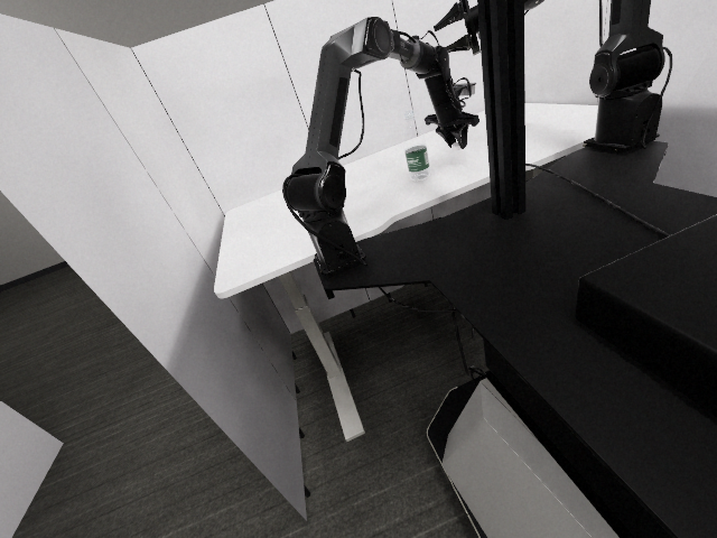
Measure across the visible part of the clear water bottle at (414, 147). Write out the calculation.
Real span ≈ 17.9 cm
Edges: (408, 109), (420, 180)
Apparent span = √((420 − 408)² + (180 − 109)²) = 72 px
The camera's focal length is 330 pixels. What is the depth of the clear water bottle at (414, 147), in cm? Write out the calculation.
Depth = focal length × real span / apparent span = 330 × 17.9 / 72 = 82.0 cm
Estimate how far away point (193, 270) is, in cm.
80.1
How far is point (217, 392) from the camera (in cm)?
69.5
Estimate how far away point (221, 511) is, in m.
1.06
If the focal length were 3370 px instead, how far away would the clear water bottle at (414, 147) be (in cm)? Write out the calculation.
Depth = focal length × real span / apparent span = 3370 × 17.9 / 72 = 837.8 cm
